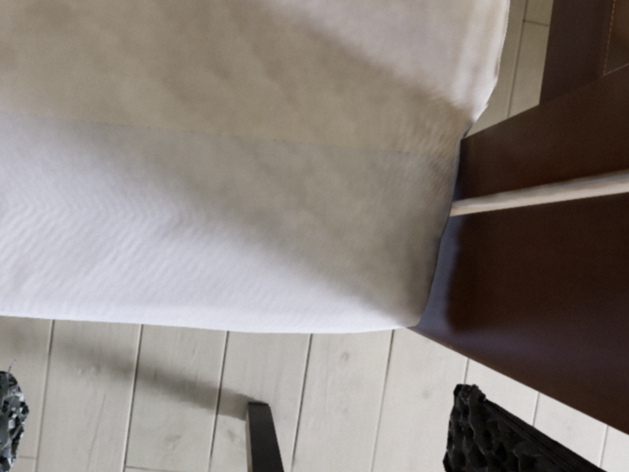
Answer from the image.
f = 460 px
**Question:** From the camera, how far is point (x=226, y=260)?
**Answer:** It's roughly 36 centimetres from the lens.

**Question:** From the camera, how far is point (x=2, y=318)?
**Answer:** It's roughly 77 centimetres from the lens.

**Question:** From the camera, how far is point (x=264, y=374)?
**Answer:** It's roughly 85 centimetres from the lens.

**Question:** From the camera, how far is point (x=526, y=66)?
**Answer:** It's roughly 95 centimetres from the lens.

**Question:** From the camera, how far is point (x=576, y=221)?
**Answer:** It's roughly 26 centimetres from the lens.

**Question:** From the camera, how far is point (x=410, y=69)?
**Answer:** It's roughly 40 centimetres from the lens.

